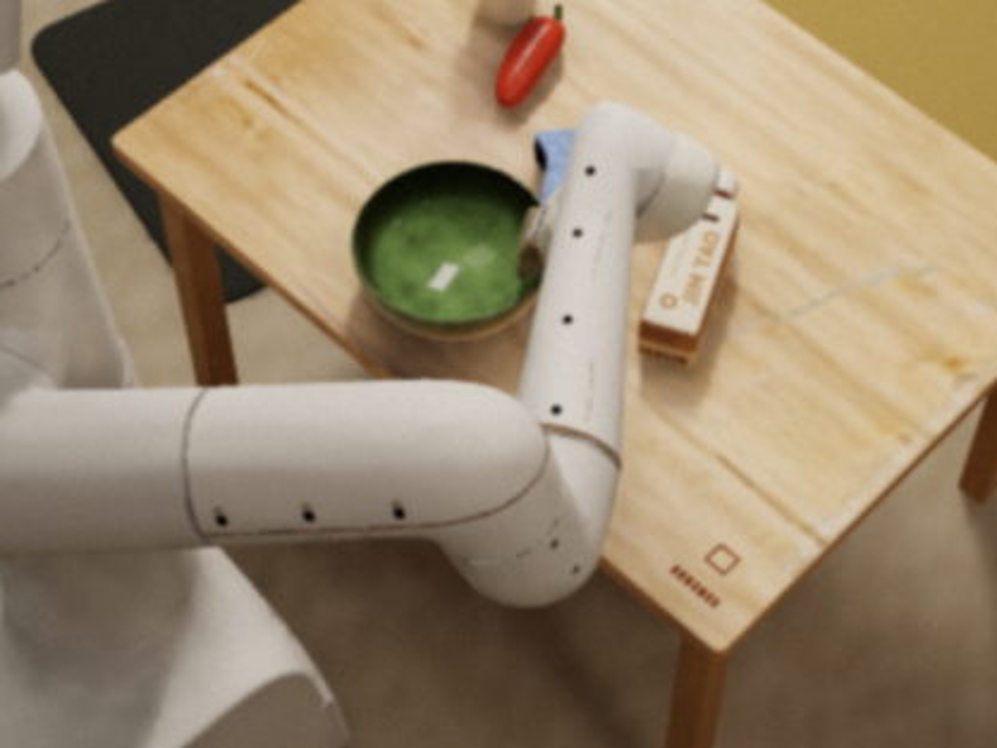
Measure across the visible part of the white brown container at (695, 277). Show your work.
Real size ≈ 6.0 cm
Edge pixels: (659, 266), (721, 286)
Size in pixels = sqrt((721 - 659)^2 + (286 - 266)^2) = 65 px
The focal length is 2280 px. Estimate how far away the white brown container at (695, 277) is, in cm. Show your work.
Depth = focal length * real size / size in pixels = 2280 * 6.0 / 65 = 210.5 cm
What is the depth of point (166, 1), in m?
2.963
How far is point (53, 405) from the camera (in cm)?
161.0
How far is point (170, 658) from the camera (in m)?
2.108
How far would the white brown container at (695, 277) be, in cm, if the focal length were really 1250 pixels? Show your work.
Depth = focal length * real size / size in pixels = 1250 * 6.0 / 65 = 115.4 cm
